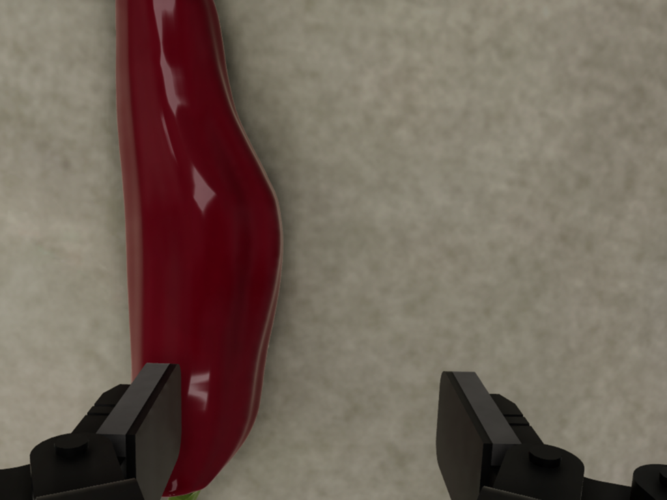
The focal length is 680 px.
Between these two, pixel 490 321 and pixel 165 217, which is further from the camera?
pixel 490 321

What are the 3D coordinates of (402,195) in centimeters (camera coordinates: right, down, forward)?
(2.1, -1.6, 20.6)

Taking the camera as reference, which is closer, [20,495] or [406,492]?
[20,495]

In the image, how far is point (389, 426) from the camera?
22.1 cm

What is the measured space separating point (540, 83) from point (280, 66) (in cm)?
7.6

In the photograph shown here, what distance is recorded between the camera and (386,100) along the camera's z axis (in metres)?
0.200

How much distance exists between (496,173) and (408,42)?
1.84 inches

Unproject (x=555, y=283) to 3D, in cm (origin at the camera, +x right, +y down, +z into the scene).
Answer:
(7.0, 1.1, 21.5)

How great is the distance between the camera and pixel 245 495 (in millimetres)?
223

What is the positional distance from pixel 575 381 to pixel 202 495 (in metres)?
0.127

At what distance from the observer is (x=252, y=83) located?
196 millimetres

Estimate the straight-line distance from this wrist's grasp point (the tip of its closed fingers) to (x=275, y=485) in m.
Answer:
0.084

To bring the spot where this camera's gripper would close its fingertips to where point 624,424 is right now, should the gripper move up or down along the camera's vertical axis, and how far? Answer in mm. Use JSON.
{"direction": "down", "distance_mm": 22}

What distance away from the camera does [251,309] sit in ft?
0.576

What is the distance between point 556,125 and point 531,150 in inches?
0.40

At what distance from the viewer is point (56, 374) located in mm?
211

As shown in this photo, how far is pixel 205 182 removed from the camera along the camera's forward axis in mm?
165

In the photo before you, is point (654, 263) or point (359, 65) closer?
point (359, 65)

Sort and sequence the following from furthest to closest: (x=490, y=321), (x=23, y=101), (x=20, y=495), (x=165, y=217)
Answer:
(x=490, y=321)
(x=23, y=101)
(x=165, y=217)
(x=20, y=495)

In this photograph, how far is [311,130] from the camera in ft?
0.656

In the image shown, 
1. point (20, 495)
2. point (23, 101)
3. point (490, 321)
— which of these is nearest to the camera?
point (20, 495)

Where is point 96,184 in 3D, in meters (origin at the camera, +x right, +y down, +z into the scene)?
(-0.069, -0.019, 0.199)

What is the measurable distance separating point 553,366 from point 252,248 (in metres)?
0.111

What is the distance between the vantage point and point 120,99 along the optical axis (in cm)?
17.9

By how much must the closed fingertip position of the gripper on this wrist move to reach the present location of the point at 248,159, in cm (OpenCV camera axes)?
(-1.6, -5.9, 2.2)

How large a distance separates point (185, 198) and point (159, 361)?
0.142ft

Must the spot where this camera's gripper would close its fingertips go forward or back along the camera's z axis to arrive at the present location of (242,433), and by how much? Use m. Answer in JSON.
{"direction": "forward", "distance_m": 0.036}
